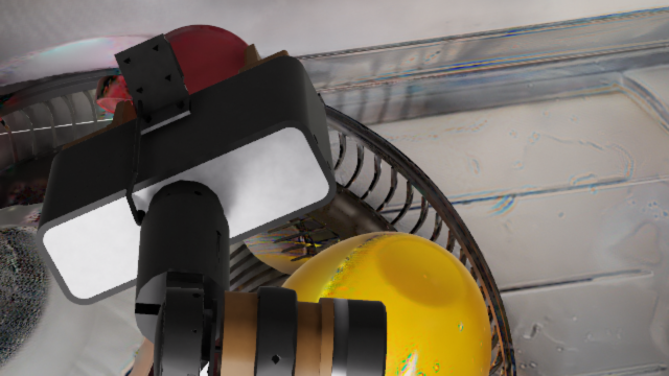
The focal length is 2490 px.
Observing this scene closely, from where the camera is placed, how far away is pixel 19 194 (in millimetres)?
1682

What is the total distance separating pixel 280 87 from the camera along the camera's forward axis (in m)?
1.207

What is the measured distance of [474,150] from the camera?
5.649ft

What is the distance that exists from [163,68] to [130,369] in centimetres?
32.8

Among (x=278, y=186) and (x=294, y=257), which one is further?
(x=294, y=257)

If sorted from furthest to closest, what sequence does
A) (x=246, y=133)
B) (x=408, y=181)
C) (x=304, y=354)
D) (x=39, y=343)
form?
(x=408, y=181), (x=39, y=343), (x=246, y=133), (x=304, y=354)

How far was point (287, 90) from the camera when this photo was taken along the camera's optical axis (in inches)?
47.34

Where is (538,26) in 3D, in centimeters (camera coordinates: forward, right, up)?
(169.8, 13.9, 11.0)

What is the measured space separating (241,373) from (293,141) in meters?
0.162

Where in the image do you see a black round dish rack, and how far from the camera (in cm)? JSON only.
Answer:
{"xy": [347, 220], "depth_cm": 167.6}

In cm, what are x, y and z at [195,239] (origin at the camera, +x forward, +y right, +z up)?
(111.7, -6.2, -2.3)

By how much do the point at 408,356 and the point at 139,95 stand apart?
0.344 meters

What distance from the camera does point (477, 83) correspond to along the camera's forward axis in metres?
1.737

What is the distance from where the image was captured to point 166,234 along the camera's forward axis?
1122 millimetres

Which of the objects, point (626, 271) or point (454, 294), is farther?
point (626, 271)

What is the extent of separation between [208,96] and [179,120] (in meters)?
0.022

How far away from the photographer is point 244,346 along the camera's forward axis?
1.045 metres

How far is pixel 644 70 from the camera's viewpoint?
1.744m
